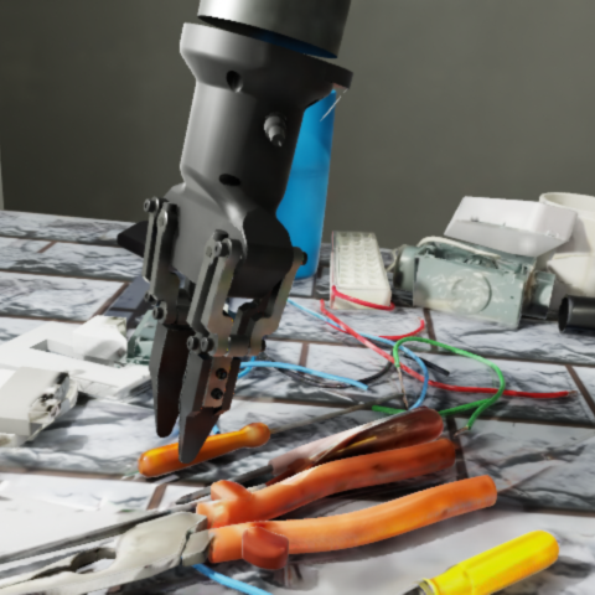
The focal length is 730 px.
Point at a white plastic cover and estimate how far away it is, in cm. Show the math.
Location: (503, 229)
Endpoints: (456, 209), (568, 239)
Apparent size = √((568 − 456)² + (239 − 209)²) = 116 px
Actual size ≈ 10.2 cm
Depth = focal length × actual size / apparent size = 730 × 10.2 / 116 = 64.2 cm
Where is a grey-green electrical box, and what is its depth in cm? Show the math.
Location: (496, 294)
Endpoints: (394, 265), (550, 298)
Apparent size = √((550 − 394)² + (298 − 265)²) = 159 px
Actual size ≈ 13.4 cm
Depth = focal length × actual size / apparent size = 730 × 13.4 / 159 = 61.5 cm
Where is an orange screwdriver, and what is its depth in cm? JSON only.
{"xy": [163, 458], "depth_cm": 36.0}
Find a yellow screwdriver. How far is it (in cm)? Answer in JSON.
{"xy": [496, 563], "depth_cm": 30.6}
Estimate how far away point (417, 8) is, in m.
2.014
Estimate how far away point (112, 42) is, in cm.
203.6
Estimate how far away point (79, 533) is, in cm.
31.0
